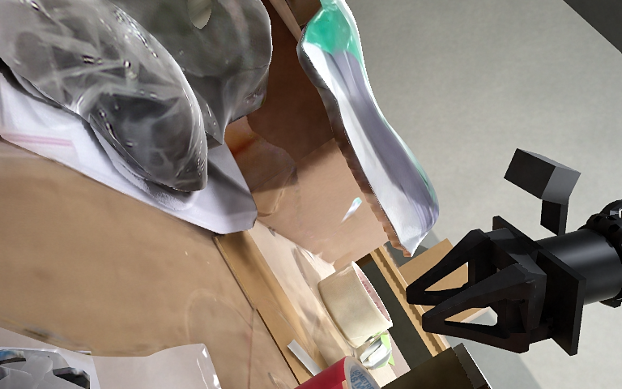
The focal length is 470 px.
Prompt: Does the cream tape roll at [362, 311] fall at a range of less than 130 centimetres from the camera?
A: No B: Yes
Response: B

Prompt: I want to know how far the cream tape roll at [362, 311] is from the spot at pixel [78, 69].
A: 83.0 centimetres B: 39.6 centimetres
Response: B

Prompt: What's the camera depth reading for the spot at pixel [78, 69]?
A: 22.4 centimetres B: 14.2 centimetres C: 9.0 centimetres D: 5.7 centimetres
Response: A

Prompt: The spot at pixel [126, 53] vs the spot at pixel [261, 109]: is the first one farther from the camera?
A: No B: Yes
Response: A

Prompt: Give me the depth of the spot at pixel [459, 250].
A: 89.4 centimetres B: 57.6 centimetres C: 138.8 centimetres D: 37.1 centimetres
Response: D

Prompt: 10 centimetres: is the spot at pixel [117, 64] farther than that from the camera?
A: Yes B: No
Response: A

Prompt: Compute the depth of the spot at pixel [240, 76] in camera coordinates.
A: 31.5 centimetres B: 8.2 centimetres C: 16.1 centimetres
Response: A

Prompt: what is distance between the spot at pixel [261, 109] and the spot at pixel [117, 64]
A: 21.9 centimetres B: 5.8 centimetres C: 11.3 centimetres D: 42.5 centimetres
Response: A

